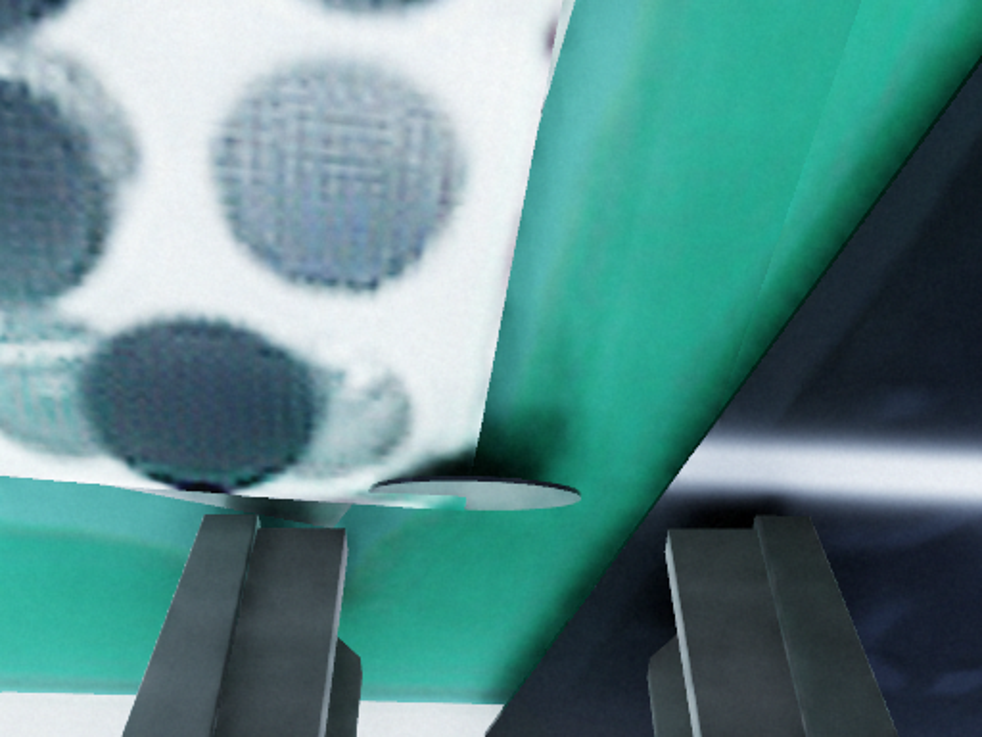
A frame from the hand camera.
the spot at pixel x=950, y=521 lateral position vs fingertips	Right by 4.0 cm
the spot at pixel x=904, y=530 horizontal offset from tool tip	Right by 3.6 cm
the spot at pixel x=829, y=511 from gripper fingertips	3.0 cm
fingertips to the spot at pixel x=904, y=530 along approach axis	0.6 cm
